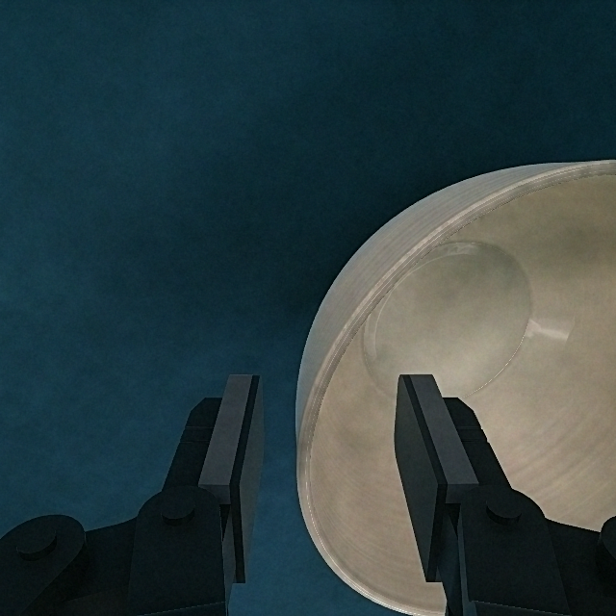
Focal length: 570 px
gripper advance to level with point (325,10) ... 2 inches
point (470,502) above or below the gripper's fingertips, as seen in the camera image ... below
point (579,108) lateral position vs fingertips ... 3 inches to the right
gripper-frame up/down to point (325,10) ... 3 inches up
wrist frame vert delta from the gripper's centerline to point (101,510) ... 2 inches down
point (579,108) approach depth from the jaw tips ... 3 inches
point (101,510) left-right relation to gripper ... left
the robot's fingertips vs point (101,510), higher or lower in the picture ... higher
